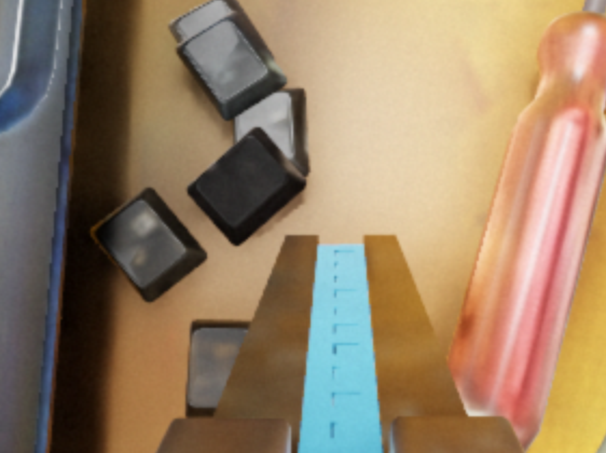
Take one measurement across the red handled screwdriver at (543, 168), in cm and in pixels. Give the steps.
Physical size ≈ 1.3 cm
Edge pixels: (502, 158), (601, 183)
Size in the image = √((601 - 502)² + (183 - 158)²) = 102 px
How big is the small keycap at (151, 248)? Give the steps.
Physical size ≈ 1.3 cm
Edge pixels: (118, 207), (178, 281)
Size in the image = √((178 - 118)² + (281 - 207)²) = 95 px
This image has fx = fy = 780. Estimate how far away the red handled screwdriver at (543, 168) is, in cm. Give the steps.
Distance = focal length · physical size / size in the image = 780 · 1.3 / 102 = 9.9 cm
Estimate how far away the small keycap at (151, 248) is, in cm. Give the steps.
Distance = focal length · physical size / size in the image = 780 · 1.3 / 95 = 10.7 cm
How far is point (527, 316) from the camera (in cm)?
9.4
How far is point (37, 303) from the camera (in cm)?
8.0
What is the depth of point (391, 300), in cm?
6.7
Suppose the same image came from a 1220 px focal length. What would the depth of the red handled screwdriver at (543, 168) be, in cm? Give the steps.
Distance = focal length · physical size / size in the image = 1220 · 1.3 / 102 = 15.5 cm
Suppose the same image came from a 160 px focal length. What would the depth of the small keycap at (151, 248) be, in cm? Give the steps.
Distance = focal length · physical size / size in the image = 160 · 1.3 / 95 = 2.2 cm
